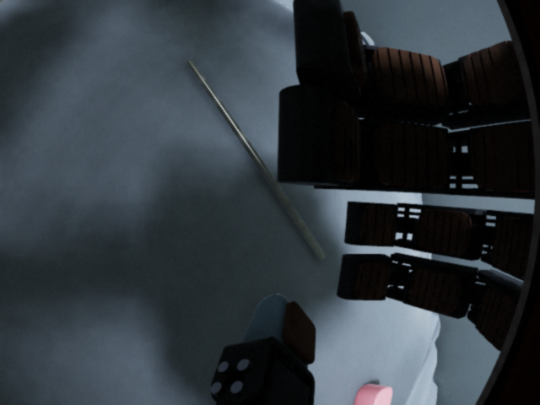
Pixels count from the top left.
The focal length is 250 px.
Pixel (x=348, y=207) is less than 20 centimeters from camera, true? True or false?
true

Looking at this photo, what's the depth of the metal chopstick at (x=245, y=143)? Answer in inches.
6.4 inches or so.

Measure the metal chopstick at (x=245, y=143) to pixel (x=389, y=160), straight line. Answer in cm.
I get 11.7 centimeters.

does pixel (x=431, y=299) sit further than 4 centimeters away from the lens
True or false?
true

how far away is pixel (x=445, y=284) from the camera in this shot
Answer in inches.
The camera is 3.1 inches from pixel (x=445, y=284).

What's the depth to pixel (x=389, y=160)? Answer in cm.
About 6.1 centimeters.

